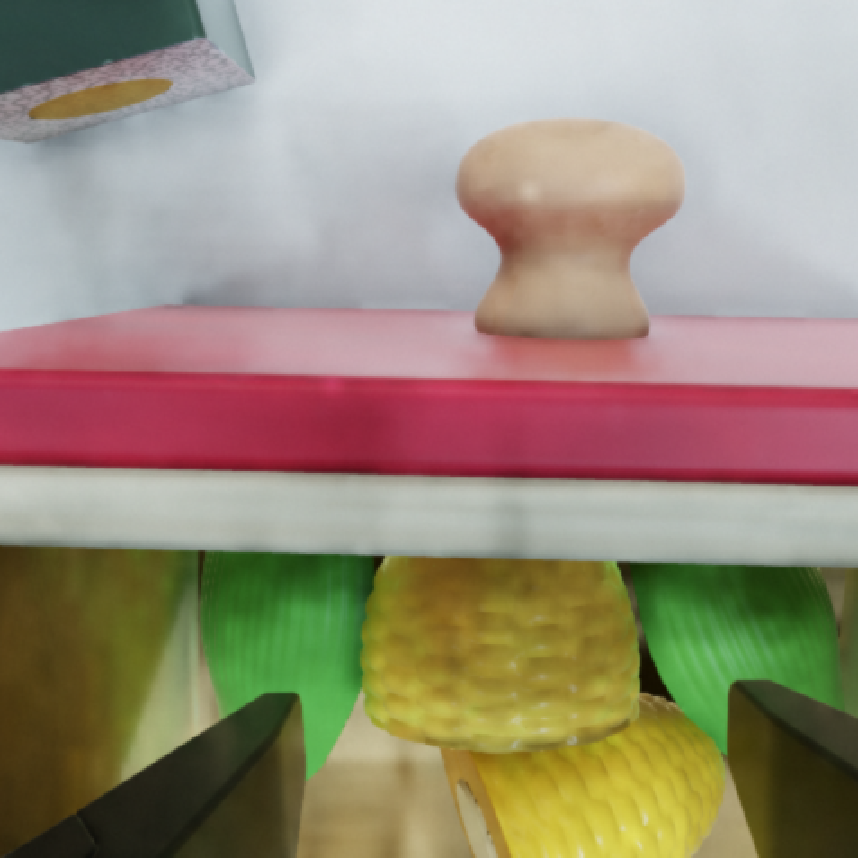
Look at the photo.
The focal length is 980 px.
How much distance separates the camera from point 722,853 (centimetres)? 16.1
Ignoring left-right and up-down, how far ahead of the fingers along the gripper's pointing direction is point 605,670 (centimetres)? 1.2
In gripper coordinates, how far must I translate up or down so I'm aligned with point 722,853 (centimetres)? 4.5 down
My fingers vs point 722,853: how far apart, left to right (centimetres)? 3.8 right
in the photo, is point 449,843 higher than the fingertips no
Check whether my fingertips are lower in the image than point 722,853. no
